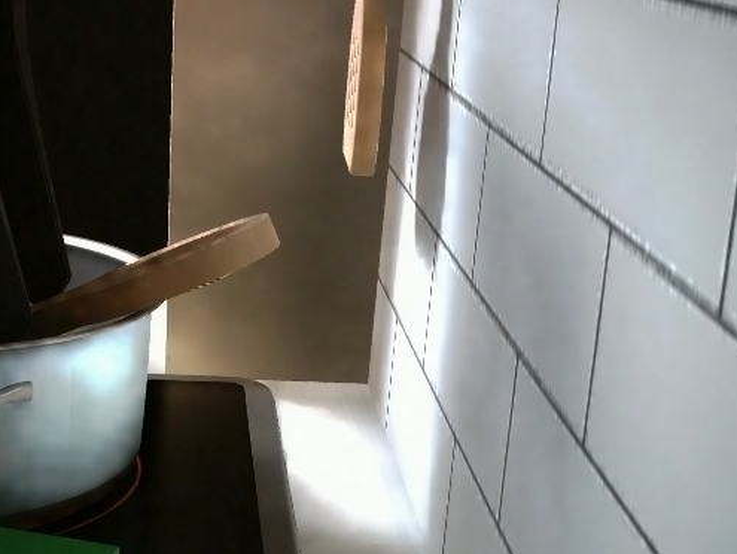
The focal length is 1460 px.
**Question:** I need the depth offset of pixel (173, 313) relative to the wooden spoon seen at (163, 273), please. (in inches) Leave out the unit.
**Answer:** 5.2

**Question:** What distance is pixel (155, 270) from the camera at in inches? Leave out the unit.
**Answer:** 13.7

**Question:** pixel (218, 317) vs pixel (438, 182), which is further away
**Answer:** pixel (218, 317)

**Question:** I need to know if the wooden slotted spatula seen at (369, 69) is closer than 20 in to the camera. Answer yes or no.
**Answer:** yes

